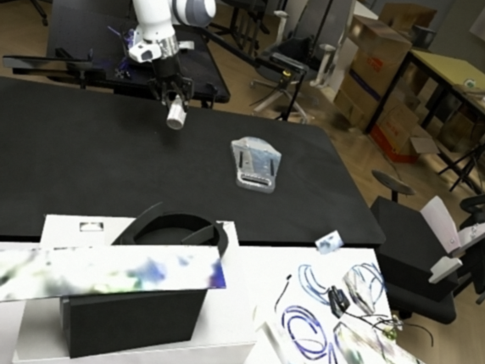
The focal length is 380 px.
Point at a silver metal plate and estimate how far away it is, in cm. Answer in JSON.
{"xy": [249, 146], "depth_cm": 137.3}
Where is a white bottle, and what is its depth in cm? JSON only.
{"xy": [174, 117], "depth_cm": 113.4}
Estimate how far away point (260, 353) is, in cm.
86.0
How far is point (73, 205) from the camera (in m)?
0.962
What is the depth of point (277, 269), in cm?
105.4
